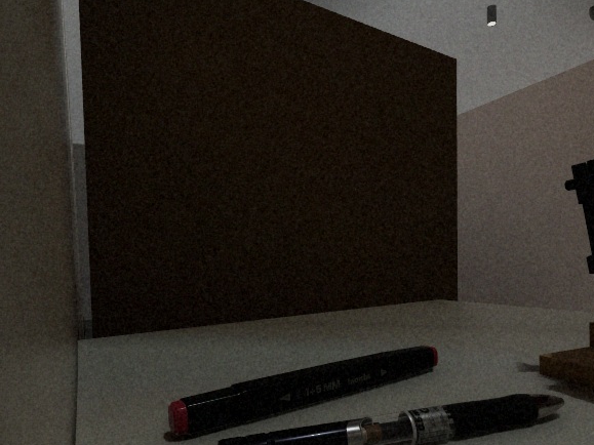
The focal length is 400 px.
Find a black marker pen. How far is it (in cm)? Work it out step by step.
Position in the image: (338, 378)
Opposite edges: (312, 367), (321, 401)
Size in the image = √((321 - 312)² + (401 - 367)²) = 35 px
True size ≈ 1.7 cm
Depth = focal length × true size / size in the image = 400 × 1.7 / 35 = 19.4 cm
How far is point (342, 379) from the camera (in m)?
0.20
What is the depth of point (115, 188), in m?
0.54
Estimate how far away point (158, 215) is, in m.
0.57
